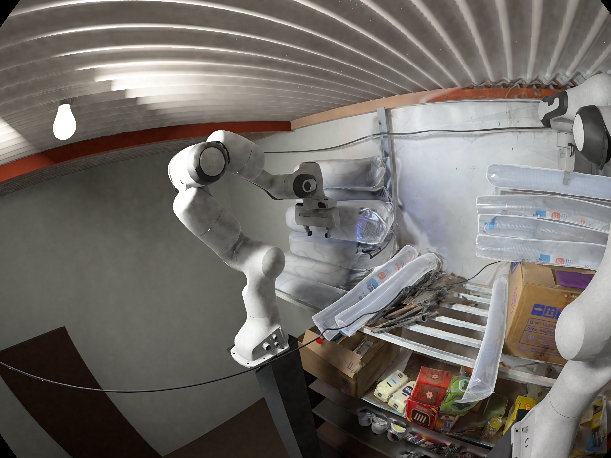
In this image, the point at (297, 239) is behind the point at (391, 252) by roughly 17 cm.
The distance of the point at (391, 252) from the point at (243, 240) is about 66 cm.
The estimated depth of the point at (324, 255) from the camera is 116 cm.
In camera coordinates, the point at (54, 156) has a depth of 65 cm.
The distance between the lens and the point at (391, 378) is 112 cm.
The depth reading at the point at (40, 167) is 61 cm.
